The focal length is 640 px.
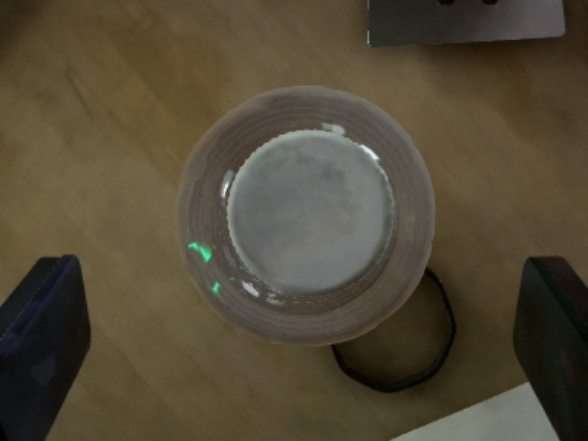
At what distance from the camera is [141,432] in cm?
30.1

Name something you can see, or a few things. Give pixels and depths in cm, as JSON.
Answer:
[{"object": "black ring", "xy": [372, 383], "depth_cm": 29.0}]

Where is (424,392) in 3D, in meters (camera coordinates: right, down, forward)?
(0.062, 0.081, 0.301)

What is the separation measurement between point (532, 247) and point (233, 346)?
149 mm

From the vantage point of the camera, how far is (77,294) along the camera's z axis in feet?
0.399

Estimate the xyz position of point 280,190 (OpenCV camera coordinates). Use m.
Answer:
(-0.002, -0.005, 0.105)

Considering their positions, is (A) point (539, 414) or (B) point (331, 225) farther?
(A) point (539, 414)

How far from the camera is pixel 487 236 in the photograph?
301 millimetres

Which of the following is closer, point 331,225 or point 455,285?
point 331,225

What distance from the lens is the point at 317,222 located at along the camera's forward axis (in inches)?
4.13

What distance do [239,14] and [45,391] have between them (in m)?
0.233

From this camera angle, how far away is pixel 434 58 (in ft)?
0.990

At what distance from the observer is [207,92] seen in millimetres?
302

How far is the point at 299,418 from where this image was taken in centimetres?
30.1

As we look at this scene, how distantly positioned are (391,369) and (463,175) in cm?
9.8

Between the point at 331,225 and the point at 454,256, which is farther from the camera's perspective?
the point at 454,256

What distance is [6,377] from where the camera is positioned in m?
0.093

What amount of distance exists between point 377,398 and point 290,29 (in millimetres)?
179
